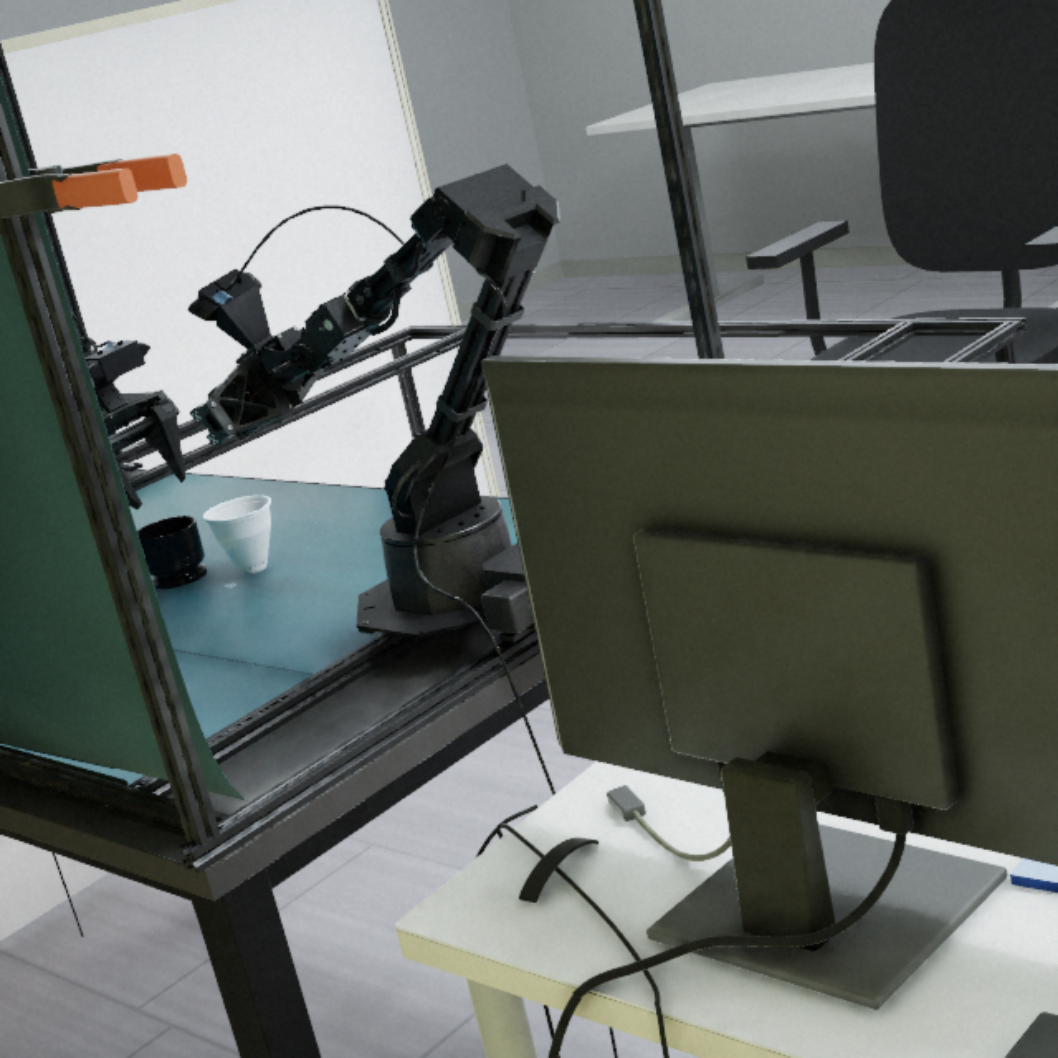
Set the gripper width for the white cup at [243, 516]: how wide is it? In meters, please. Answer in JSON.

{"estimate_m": 0.06}

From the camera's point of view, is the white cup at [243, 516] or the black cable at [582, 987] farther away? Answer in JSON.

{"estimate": "white cup"}

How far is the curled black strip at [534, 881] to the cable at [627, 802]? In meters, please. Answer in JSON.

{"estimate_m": 0.12}

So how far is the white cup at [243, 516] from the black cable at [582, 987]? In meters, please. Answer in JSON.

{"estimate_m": 0.98}

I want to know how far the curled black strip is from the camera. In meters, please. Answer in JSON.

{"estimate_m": 1.29}

